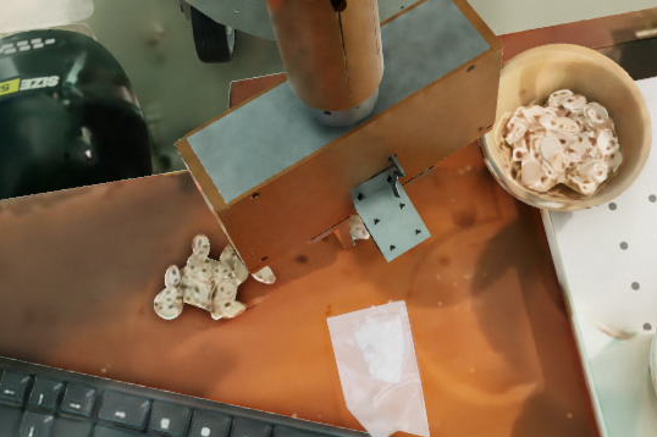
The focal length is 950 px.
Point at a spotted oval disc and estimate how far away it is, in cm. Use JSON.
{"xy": [219, 303], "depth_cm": 57.7}
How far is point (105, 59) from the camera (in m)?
1.09
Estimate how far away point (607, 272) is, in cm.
57.3
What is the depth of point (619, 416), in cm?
55.1
